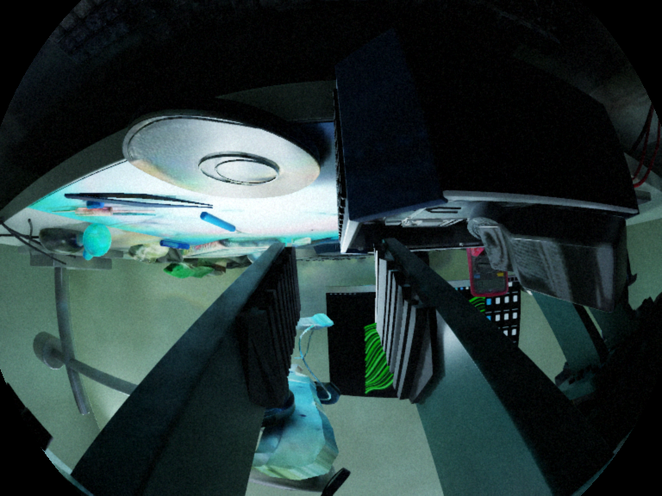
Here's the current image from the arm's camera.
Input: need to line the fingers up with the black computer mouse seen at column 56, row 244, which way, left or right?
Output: left
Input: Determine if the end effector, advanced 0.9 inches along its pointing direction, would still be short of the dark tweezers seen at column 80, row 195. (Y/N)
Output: Y
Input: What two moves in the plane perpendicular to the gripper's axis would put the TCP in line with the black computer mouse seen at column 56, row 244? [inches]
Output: left: 13.7 / down: 0.4
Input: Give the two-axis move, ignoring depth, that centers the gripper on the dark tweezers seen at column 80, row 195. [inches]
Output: left: 7.0 / up: 1.5
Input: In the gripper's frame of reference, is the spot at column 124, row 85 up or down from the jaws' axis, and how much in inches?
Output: up: 6.9
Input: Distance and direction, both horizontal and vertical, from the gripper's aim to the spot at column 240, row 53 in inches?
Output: left: 3.9 / up: 7.0
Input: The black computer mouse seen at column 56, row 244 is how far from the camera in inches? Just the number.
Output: 6.4
